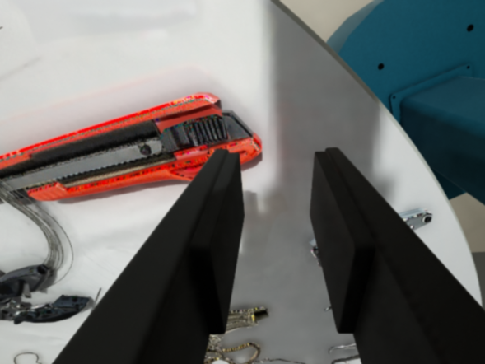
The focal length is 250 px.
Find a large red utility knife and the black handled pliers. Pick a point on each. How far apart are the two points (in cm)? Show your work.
Large red utility knife: pixel (137, 148), depth ~ 12.7 cm
Black handled pliers: pixel (29, 275), depth ~ 17.1 cm
Gap across the image ~ 12.5 cm
Depth gap = 17.1 - 12.7 = 4.4 cm
Distance = sqrt(gap across the image**2 + depth gap**2) = sqrt(12.5**2 + 4.4**2) = 13.3 cm
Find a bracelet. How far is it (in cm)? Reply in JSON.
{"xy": [231, 350], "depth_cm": 23.2}
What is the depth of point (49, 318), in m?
0.196
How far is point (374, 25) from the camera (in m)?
0.521
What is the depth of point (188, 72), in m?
0.119
